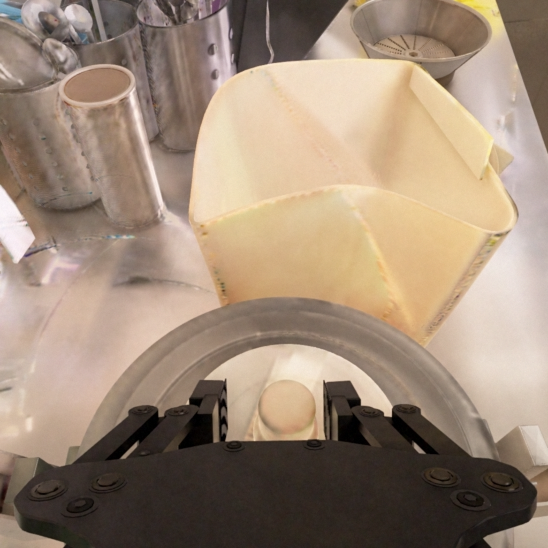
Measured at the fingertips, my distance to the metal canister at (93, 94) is 13.5 inches.
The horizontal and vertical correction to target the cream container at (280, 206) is 0.1 inches to the right and 2.6 inches up.
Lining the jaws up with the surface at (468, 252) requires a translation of 4.0 inches to the right and 1.6 inches up.
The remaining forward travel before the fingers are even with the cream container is 4.0 inches.
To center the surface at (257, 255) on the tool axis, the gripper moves 0.4 inches to the left and 1.5 inches up.
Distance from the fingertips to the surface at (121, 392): 3.5 inches.
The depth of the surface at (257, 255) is 10.9 inches.
